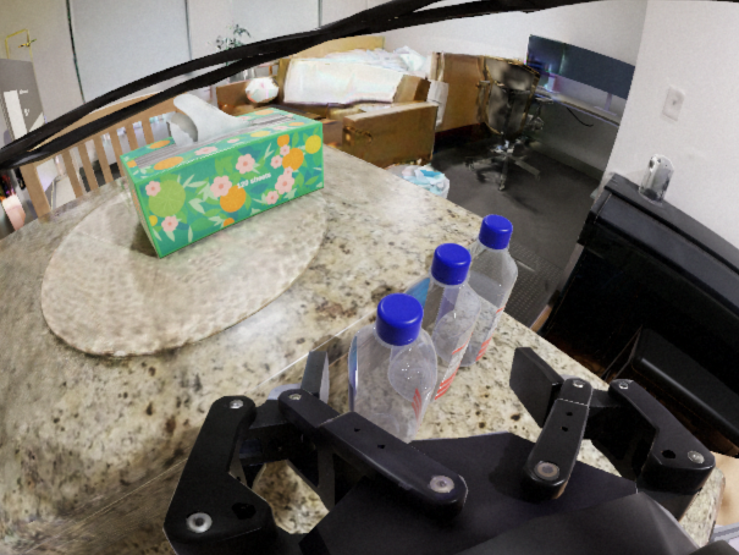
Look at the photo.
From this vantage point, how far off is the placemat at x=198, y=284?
about 0.305 m

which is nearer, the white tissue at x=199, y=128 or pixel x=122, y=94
pixel x=122, y=94

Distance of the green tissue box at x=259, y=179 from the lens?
about 0.373 m

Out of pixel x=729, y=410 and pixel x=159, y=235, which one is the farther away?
pixel x=729, y=410

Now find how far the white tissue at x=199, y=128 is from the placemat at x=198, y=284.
about 0.178 m

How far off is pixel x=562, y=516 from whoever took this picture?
about 0.035 m

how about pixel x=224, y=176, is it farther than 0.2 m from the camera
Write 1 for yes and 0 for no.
1

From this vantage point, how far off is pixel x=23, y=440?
about 0.164 m

